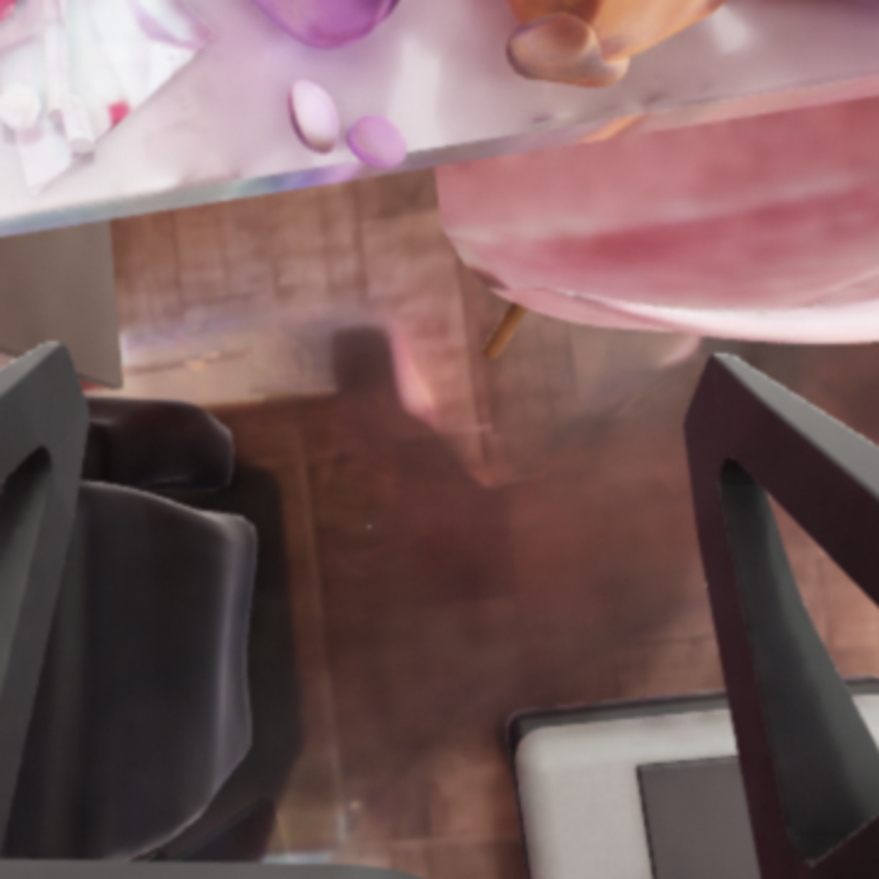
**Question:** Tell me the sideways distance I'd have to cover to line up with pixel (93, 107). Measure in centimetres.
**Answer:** 17.7 left

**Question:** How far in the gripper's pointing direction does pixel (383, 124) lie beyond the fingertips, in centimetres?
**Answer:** 31.4

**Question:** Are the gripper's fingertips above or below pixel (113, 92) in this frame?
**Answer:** below

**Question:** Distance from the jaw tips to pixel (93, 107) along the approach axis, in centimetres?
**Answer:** 38.4

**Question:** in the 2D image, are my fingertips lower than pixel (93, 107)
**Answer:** yes

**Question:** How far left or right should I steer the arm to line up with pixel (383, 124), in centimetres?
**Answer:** 0.5 left

